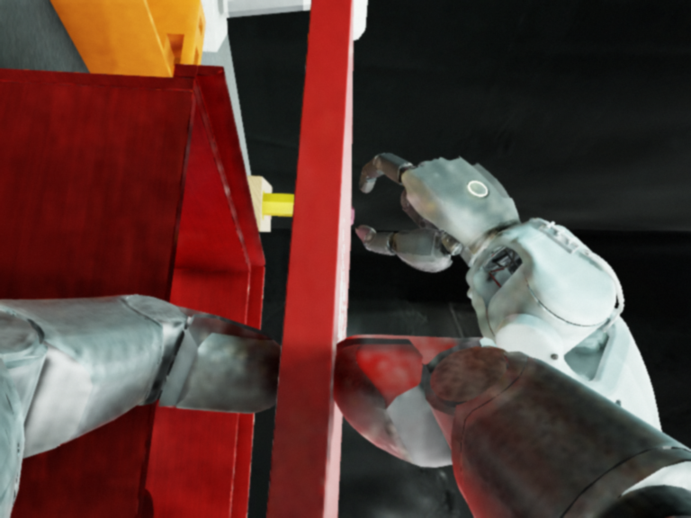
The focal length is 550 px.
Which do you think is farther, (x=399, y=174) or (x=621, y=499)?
(x=399, y=174)

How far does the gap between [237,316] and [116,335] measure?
0.664 feet

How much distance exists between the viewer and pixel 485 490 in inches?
2.52

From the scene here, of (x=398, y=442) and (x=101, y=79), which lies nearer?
(x=398, y=442)

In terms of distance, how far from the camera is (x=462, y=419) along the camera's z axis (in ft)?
0.24

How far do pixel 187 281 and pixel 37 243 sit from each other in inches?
5.94

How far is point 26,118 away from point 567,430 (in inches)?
5.57

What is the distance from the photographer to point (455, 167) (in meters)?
0.53

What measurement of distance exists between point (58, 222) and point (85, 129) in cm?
2.6

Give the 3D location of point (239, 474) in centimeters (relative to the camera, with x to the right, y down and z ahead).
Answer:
(-4.8, 9.9, 25.3)

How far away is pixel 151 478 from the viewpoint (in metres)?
0.25

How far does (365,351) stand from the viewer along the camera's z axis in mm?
94

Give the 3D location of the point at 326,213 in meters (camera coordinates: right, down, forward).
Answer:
(-0.003, -0.008, 0.093)

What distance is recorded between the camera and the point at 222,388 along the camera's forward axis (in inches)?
3.52

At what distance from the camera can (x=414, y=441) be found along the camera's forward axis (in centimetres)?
8.5

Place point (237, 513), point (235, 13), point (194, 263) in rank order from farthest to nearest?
point (235, 13)
point (194, 263)
point (237, 513)

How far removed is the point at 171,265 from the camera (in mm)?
129
